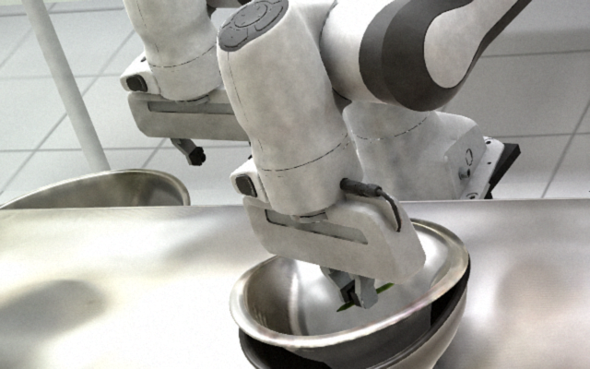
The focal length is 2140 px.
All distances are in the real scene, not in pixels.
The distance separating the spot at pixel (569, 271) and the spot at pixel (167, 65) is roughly 0.58 metres.
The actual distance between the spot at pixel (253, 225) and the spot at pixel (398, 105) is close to 0.22 metres.
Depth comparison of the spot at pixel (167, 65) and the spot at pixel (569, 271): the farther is the spot at pixel (167, 65).
